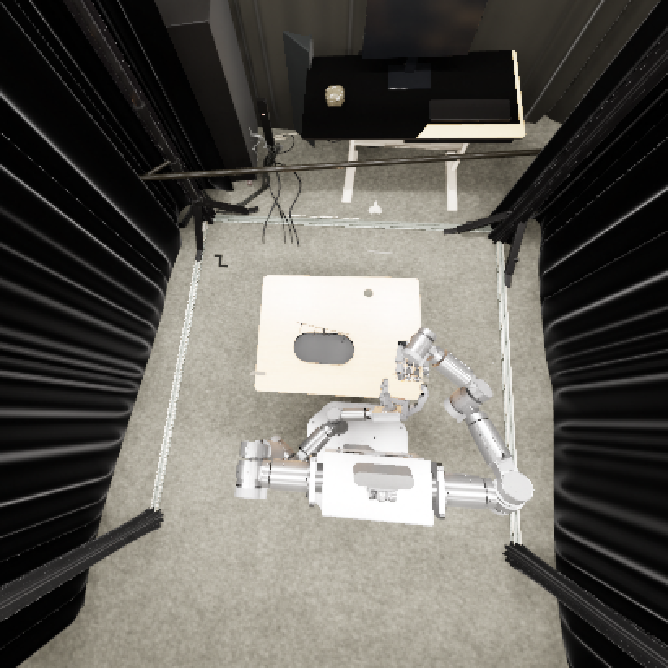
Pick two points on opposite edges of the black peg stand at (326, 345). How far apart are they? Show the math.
True size ≈ 29.4 cm
Edges: (294, 343), (353, 348)
Apparent size = √((353 − 294)² + (348 − 343)²) = 59 px
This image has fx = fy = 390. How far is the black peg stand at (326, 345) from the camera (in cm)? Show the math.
Depth = focal length × true size ÷ apparent size = 390 × 29.4 ÷ 59 = 194.3 cm
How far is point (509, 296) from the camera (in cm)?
255.2
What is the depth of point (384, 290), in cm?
197.5
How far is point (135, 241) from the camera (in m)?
2.239
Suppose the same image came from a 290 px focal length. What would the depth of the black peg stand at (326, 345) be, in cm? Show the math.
Depth = focal length × true size ÷ apparent size = 290 × 29.4 ÷ 59 = 144.5 cm
